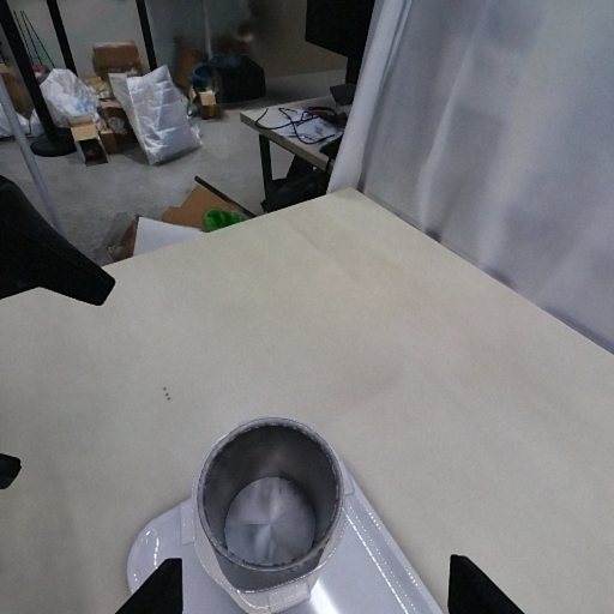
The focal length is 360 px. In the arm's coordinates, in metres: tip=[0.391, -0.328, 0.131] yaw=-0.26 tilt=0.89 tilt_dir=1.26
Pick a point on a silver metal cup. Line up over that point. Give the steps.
Silver metal cup: pixel (282, 499)
Going straight down, the gripper lands: below the image
Error right in the image: about -0.014 m
Error up in the image: about 0.055 m
Image right, in the arm's axes = (cos(yaw), sin(yaw)) = (cos(-0.26), sin(-0.26)) = (0.966, -0.257)
Image up, in the arm's axes = (-sin(yaw), cos(yaw)) = (0.257, 0.966)
Move = error right * image right + error up * image up = -0.014 * (0.966, -0.257) + 0.055 * (0.257, 0.966) = (0.001, 0.057) m
Goal = tip + move = (0.391, -0.328) + (0.001, 0.057) = (0.392, -0.271) m
Distance to move = sqrt(0.001^2 + 0.057^2) = 0.057 m
Lined up to begin with (within 0.02 m)? 0.057 >= 0.02, so no
